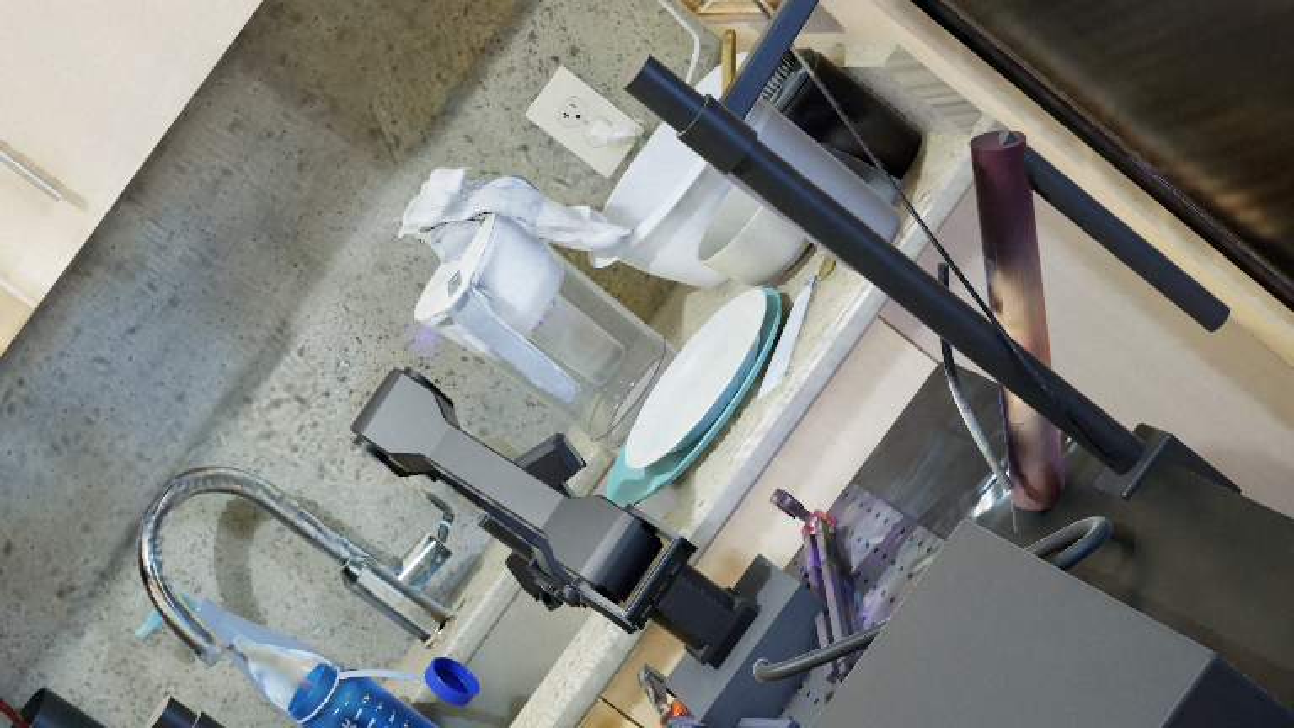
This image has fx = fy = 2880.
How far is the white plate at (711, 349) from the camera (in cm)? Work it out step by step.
Physical size ≈ 21.8 cm
Opposite edges: (634, 470), (765, 295)
Size in the image = √((765 - 634)² + (470 - 295)²) = 219 px
Depth = focal length · physical size / size in the image = 2880 · 21.8 / 219 = 286.7 cm
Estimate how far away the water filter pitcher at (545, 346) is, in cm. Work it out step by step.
Physical size ≈ 13.7 cm
Opposite edges: (519, 385), (591, 280)
Size in the image = √((591 - 519)² + (385 - 280)²) = 127 px
Depth = focal length · physical size / size in the image = 2880 · 13.7 / 127 = 310.7 cm
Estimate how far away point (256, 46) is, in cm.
319.6
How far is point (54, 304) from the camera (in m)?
3.173
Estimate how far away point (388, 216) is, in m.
3.247
